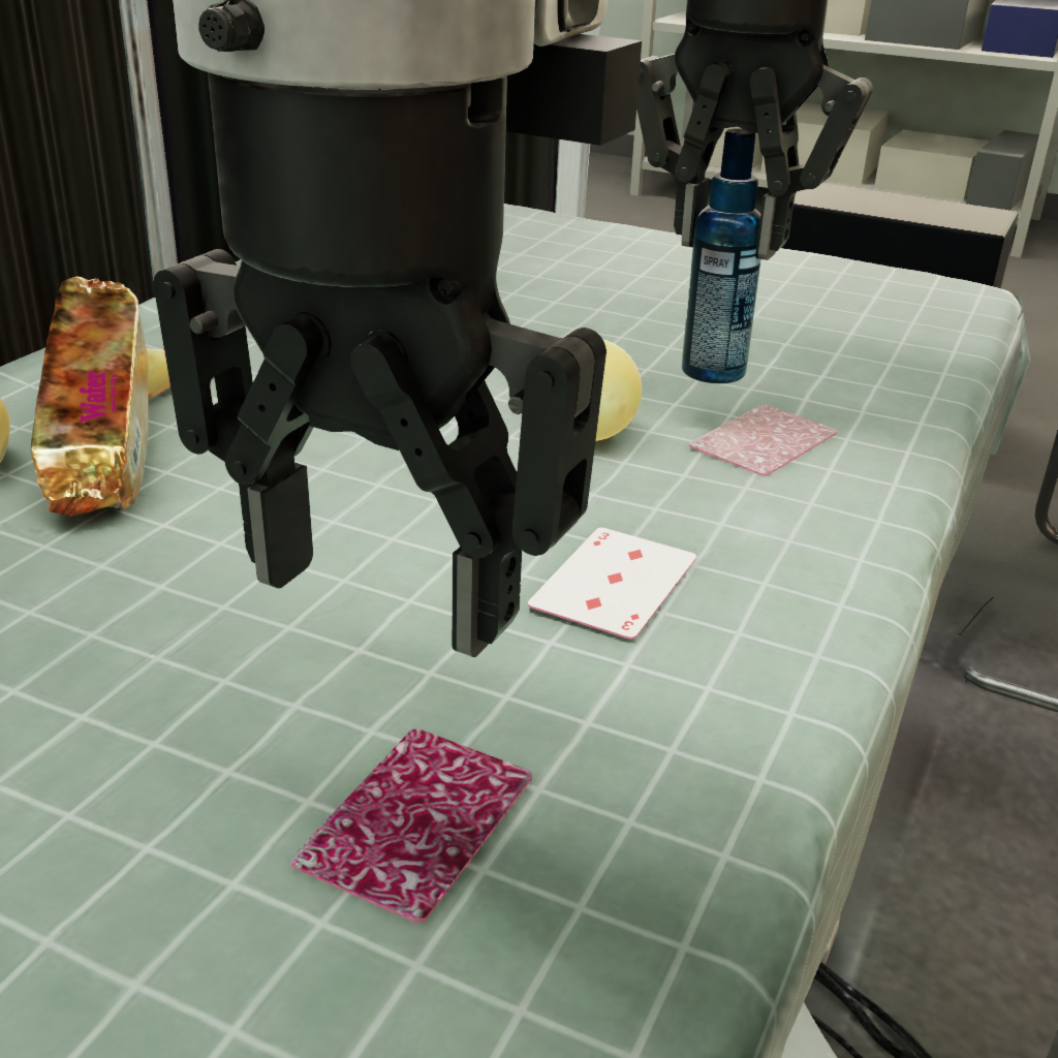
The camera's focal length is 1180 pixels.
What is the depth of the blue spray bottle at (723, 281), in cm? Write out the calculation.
Real size ≈ 12.1 cm
Endpoints: (714, 383), (734, 179)
Size in the image = sqrt((734 - 714)^2 + (383 - 179)^2) = 205 px
Depth = focal length * real size / size in the image = 1180 * 12.1 / 205 = 69.6 cm
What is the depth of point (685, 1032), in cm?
37.4
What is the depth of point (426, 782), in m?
0.47
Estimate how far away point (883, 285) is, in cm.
100.9
